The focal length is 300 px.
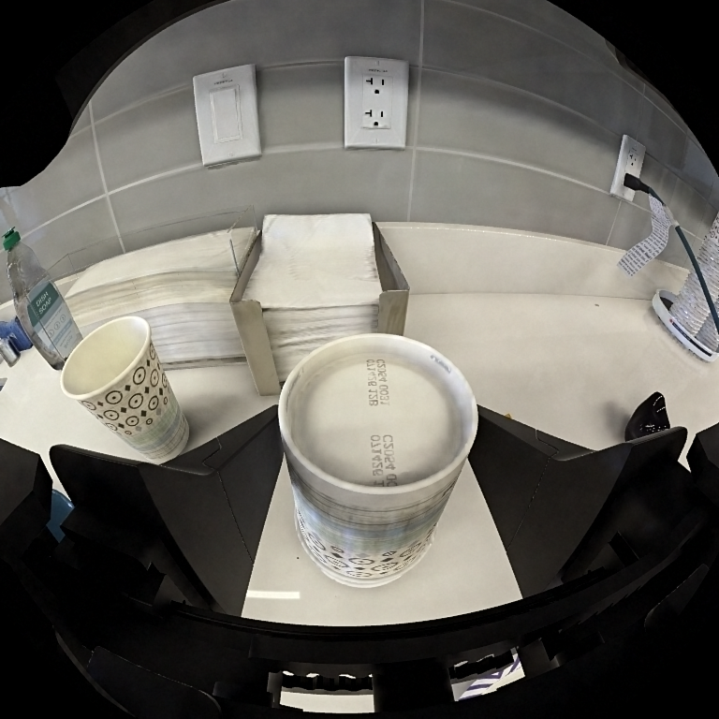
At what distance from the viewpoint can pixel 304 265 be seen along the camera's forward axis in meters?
0.280

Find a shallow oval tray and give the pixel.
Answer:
(661, 295)

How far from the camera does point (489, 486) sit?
0.276ft

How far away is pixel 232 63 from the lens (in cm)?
18.8

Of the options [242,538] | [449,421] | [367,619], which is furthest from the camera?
[367,619]

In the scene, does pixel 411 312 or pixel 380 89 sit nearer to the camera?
pixel 380 89

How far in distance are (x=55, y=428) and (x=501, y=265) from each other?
0.661 meters

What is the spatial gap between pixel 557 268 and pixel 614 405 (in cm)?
25.2

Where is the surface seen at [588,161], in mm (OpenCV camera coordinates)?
(348, -301, 290)

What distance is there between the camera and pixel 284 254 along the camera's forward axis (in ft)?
0.980

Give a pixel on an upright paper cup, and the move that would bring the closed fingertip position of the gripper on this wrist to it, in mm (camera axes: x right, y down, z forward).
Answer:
(116, 356), offset (-222, -25, 97)

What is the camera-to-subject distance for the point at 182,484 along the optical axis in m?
0.044

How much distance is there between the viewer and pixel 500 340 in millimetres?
354

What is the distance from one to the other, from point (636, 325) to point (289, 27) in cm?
70.6

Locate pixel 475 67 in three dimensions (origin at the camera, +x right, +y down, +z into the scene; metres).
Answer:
(0.135, -0.341, 0.213)

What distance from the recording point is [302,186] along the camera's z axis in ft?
1.020

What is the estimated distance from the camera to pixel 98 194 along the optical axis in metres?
0.247

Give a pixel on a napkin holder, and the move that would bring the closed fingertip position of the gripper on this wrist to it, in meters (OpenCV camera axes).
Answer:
(244, 315), offset (-0.094, -0.056, 0.109)

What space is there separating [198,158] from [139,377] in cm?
26.6

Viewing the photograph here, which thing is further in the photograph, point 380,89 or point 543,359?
point 543,359
